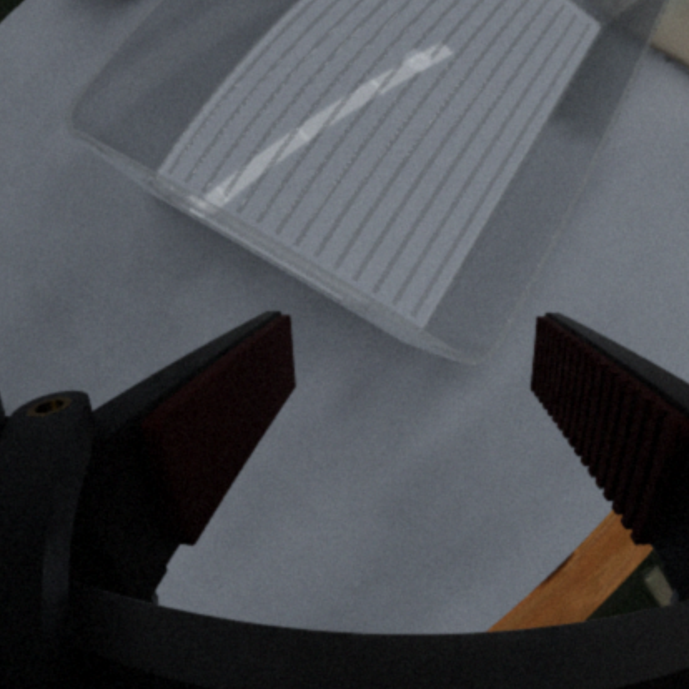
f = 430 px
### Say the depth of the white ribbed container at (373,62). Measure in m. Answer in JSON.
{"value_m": 0.182}

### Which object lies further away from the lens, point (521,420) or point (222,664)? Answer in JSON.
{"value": "point (521,420)"}

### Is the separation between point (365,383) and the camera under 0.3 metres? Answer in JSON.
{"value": true}

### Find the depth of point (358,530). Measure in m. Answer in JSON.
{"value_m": 0.199}

